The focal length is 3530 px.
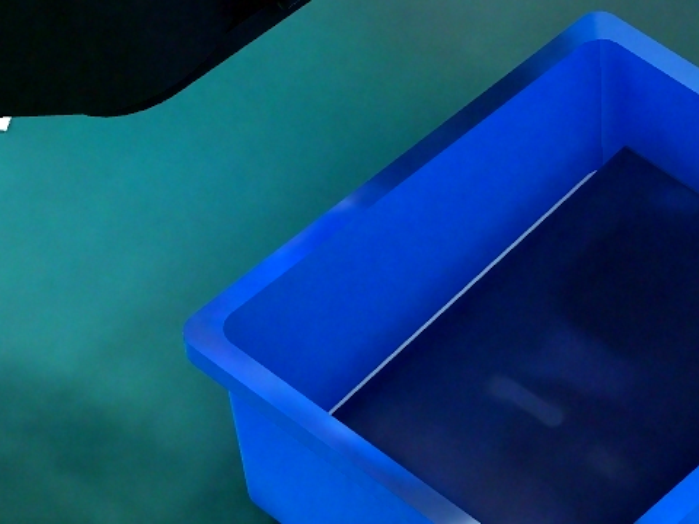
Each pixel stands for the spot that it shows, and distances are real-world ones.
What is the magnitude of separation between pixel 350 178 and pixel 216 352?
135 mm

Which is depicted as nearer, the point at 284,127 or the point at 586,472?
the point at 586,472

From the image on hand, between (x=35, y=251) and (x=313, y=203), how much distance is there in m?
0.08

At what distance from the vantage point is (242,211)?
0.98 meters

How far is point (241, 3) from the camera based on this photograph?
2.612 ft

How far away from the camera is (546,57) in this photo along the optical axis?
930 mm

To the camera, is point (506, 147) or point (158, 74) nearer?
point (158, 74)

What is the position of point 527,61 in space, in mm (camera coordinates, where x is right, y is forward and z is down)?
(47, 929, -53)

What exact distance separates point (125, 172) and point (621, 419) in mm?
178

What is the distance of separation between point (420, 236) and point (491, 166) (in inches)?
1.12

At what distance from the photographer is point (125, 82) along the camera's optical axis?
0.78 m

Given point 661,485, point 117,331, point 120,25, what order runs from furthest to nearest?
1. point 117,331
2. point 661,485
3. point 120,25

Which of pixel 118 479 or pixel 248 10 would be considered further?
pixel 118 479

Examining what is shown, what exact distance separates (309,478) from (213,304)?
0.164 ft

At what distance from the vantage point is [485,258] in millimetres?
953

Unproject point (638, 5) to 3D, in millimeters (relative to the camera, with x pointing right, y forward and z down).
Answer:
(83, 1014, -74)

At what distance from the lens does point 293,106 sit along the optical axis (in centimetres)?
99.9

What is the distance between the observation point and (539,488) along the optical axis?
0.88m

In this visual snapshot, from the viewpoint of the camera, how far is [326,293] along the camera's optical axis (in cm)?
89.7

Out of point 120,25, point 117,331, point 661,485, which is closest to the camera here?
point 120,25

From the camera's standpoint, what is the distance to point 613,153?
3.178 ft

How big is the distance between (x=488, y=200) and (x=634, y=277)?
4.8 centimetres

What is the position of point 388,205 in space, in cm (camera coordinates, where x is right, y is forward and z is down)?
(1.0, 89.8, -1.4)
